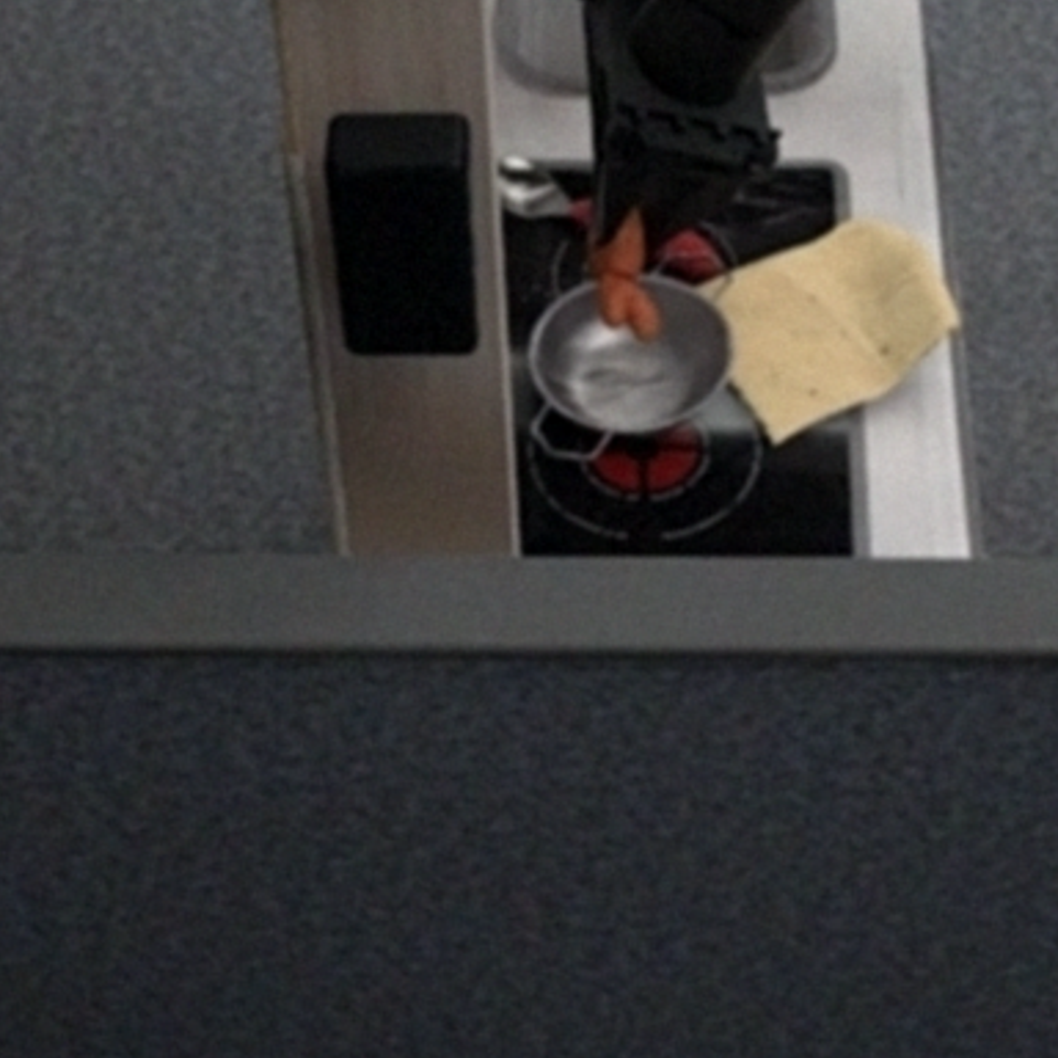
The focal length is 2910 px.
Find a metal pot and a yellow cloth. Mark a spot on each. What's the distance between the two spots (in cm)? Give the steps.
Metal pot: pixel (615, 367), depth: about 140.3 cm
Yellow cloth: pixel (863, 307), depth: about 141.6 cm
Difference across the image: about 12.5 cm
Depth difference = 141.6 - 140.3 = 1.3 cm
Straight-line distance = sqrt(difference across the image^2 + depth difference^2) = sqrt(12.5^2 + 1.3^2) = 12.6 cm
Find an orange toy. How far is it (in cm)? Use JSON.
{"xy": [615, 287], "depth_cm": 131.9}
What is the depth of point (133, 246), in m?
2.37
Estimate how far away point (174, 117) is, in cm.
247.3
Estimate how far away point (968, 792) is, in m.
1.13
